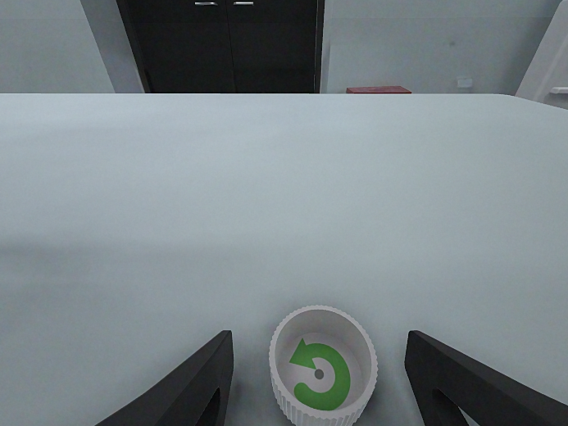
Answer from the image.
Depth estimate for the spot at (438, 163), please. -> The depth is 22.1 cm.
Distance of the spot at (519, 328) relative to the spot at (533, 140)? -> My estimate is 28.8 cm.
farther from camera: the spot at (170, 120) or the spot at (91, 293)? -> The spot at (170, 120) is farther.
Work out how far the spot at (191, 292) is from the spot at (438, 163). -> roughly 23.0 cm
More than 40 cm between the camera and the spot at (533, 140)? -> No
